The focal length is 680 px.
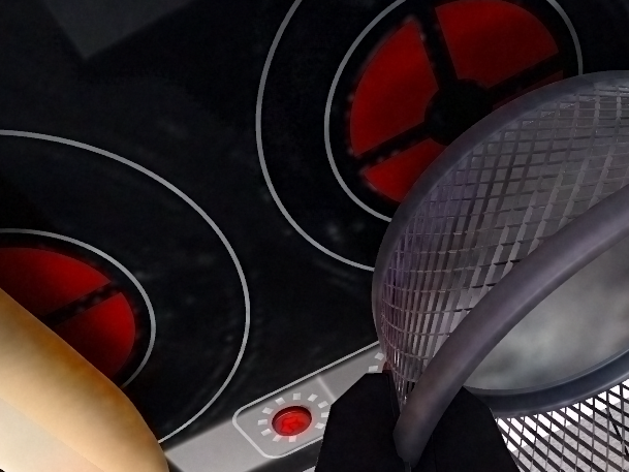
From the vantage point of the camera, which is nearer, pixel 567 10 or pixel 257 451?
pixel 567 10

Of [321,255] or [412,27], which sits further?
[321,255]

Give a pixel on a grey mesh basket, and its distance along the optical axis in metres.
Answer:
(612, 219), 0.073 metres

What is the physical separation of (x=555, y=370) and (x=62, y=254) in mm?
118

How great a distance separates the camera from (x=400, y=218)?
0.408 feet

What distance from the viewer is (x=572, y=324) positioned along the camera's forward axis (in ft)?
0.507

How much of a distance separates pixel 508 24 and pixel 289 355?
10.1 cm

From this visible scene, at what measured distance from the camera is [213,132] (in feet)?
0.471

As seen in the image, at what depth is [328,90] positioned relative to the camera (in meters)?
0.144

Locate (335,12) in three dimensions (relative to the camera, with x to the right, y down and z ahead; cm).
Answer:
(0.4, -4.4, 13.4)

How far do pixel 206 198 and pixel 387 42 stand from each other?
5.2 centimetres

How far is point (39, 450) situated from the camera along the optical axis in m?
0.140

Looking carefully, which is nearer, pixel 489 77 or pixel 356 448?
pixel 356 448

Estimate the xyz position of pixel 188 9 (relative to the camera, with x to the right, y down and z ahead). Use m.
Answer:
(-0.023, -0.042, 0.128)

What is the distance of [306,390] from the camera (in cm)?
19.7

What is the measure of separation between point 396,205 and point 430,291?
6.5 centimetres

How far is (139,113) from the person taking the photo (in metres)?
0.138

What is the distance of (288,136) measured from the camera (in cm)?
14.8
